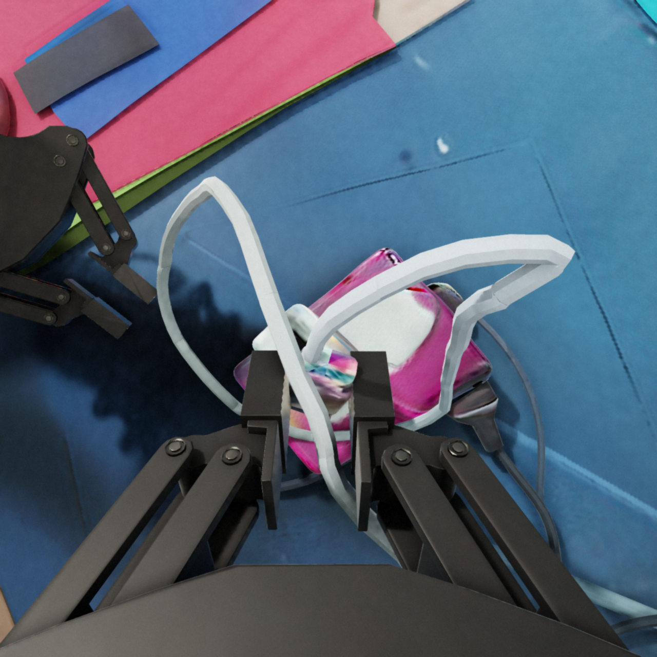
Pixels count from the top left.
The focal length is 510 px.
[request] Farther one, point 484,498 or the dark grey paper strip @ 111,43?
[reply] The dark grey paper strip @ 111,43.
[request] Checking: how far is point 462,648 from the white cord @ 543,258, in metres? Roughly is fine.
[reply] About 0.06 m.
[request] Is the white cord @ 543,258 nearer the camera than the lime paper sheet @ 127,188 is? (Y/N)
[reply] Y.
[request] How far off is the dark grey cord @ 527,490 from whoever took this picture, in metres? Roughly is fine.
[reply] About 0.23 m.
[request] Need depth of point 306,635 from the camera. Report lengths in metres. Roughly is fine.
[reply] About 0.06 m.
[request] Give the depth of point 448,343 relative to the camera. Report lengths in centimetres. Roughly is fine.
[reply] About 12 cm.
